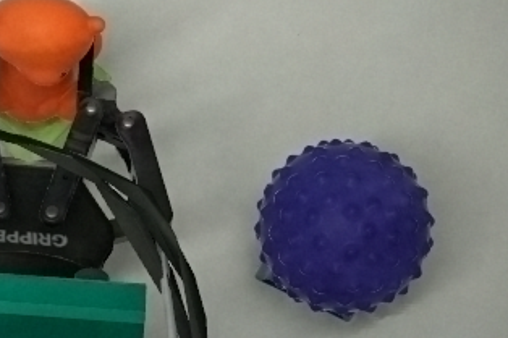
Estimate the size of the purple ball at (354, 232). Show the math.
Physical size ≈ 8.2 cm
Opposite edges: (264, 192), (422, 262)
Apparent size = √((422 - 264)² + (262 - 192)²) = 173 px
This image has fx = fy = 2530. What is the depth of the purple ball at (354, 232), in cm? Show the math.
Depth = focal length · physical size / apparent size = 2530 · 8.2 / 173 = 119.9 cm
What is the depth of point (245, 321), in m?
1.313
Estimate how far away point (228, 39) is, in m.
1.360
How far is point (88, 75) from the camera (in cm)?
122.0
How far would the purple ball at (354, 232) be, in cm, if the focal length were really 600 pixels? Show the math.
Depth = focal length · physical size / apparent size = 600 · 8.2 / 173 = 28.4 cm
